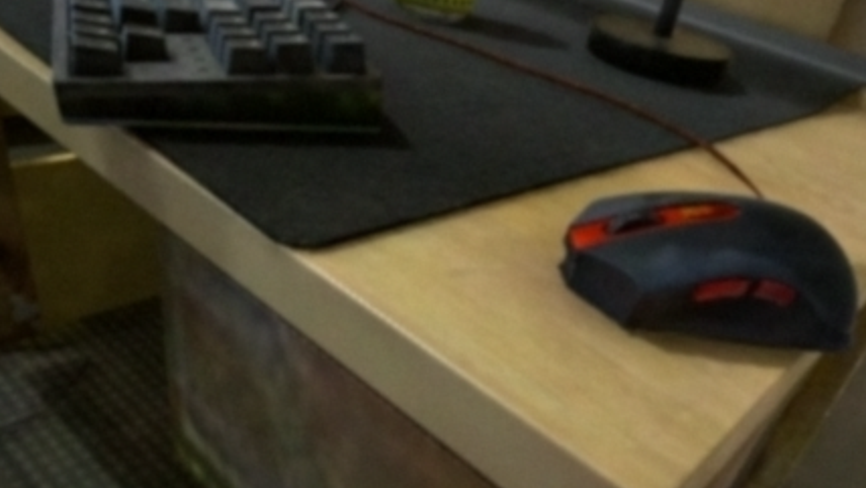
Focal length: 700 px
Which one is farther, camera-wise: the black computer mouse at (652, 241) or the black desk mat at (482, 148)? The black desk mat
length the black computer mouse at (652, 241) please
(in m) 0.104 m
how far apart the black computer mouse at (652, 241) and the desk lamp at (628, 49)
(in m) 0.353 m
